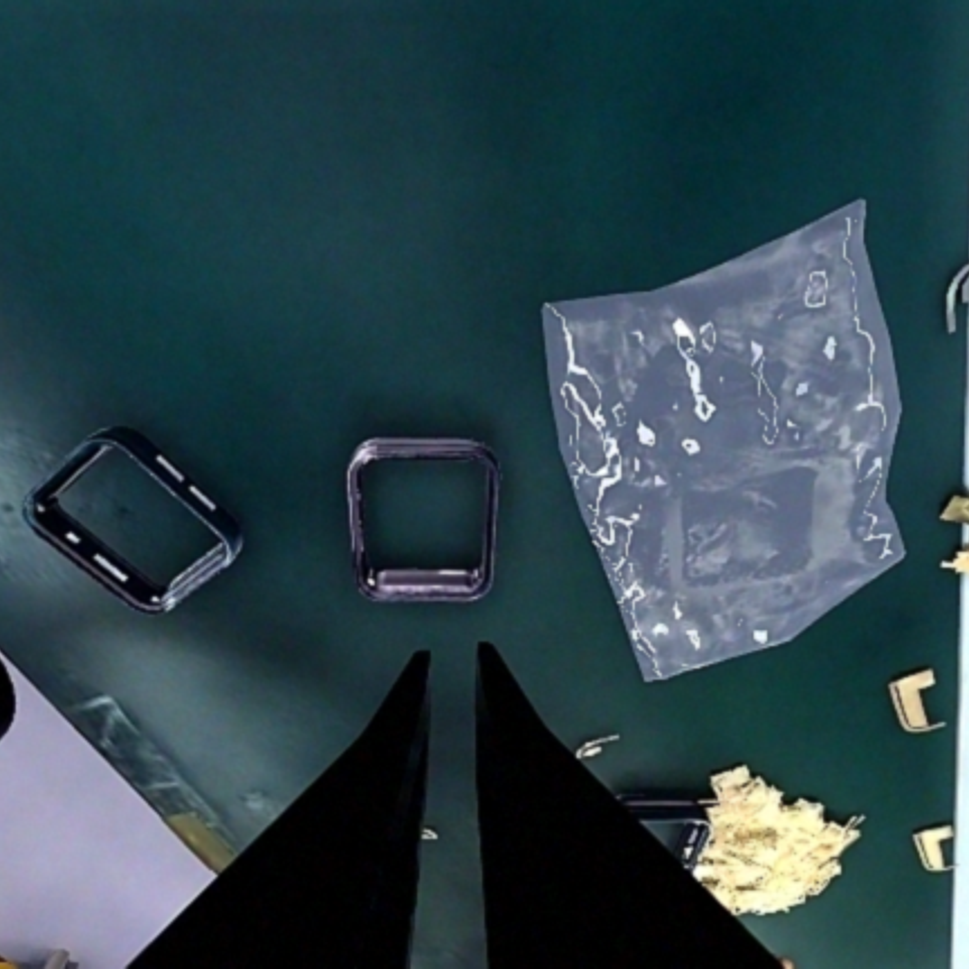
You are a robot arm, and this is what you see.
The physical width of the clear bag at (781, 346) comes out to 9 cm.
